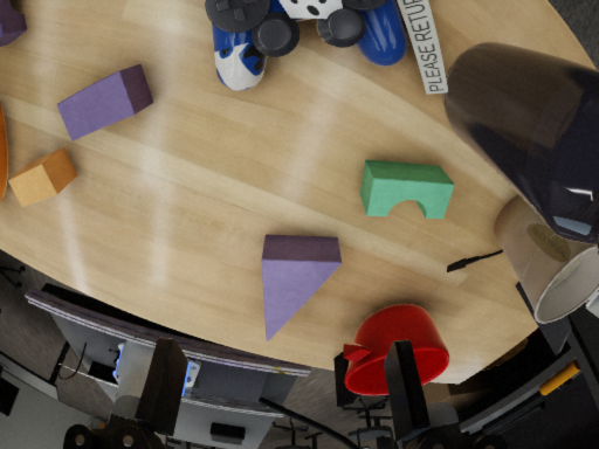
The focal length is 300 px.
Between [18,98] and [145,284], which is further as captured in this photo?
[145,284]

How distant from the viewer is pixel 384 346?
0.315 metres

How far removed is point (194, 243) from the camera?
31.4 cm

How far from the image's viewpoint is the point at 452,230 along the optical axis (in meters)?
0.303

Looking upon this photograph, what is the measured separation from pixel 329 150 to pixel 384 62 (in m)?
0.092

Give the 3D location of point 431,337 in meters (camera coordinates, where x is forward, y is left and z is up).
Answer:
(0.314, -0.156, -0.134)

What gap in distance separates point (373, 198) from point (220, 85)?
0.153 metres

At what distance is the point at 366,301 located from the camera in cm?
37.2

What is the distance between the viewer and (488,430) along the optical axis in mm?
700

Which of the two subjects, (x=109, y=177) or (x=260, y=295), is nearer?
(x=109, y=177)

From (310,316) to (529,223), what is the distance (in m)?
0.291

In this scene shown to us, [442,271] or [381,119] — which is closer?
[381,119]

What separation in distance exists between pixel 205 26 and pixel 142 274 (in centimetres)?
29.9

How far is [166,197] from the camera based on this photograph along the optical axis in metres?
0.278

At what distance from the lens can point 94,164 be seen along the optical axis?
0.829 feet

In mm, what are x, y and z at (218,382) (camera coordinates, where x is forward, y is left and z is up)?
(602, 186, -362)

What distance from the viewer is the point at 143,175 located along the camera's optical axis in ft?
0.863
